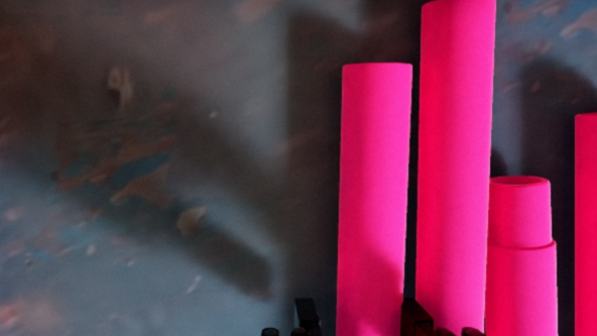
Which way should the end effector shift to line up with the point at (575,174), left or right?
=> right
Along the direction of approach, how far does the point at (575,174) lie ahead of the tips (millimetres)? Spell it out.
=> ten millimetres
